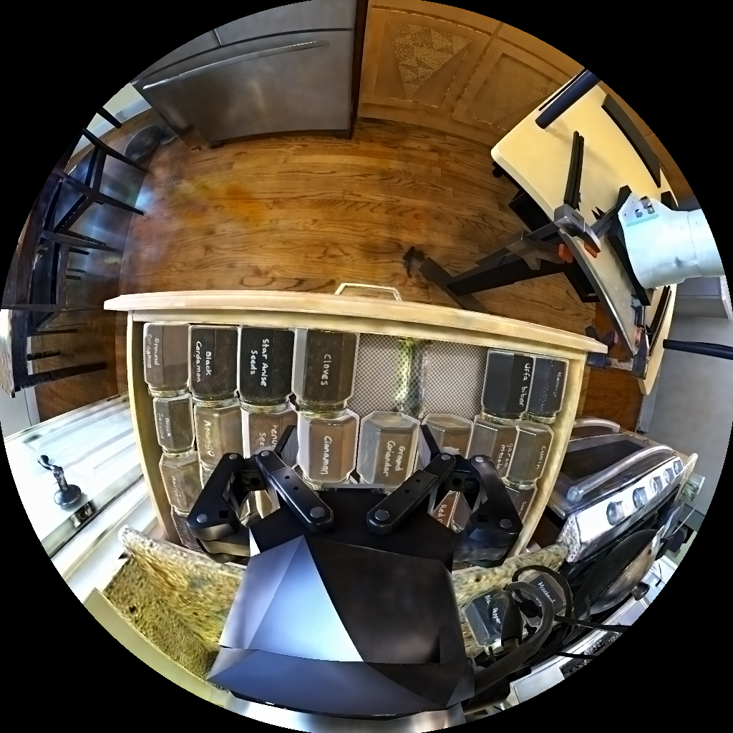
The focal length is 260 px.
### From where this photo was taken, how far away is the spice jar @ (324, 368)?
27.0 cm

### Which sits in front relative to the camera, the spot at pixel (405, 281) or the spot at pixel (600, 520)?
the spot at pixel (600, 520)

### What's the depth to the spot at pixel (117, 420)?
57.3 cm

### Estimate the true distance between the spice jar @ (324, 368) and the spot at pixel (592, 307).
182.1 cm

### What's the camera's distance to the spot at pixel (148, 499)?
35.0 cm

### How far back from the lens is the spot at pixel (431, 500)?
11.0 cm

